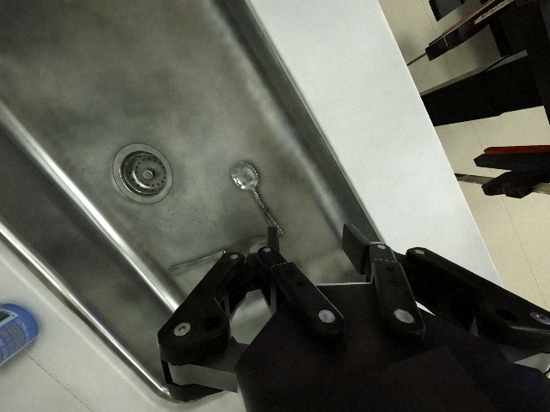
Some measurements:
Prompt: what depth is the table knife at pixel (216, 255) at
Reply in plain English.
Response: That's 16.2 inches.

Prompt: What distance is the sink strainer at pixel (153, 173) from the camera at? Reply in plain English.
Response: Around 16.3 inches.

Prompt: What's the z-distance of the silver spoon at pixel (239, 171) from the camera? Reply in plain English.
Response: That's 14.3 inches.

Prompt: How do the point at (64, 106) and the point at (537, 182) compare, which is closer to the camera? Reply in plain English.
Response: Looks like the point at (537, 182).

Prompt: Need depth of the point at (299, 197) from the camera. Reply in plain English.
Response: 14.8 inches.

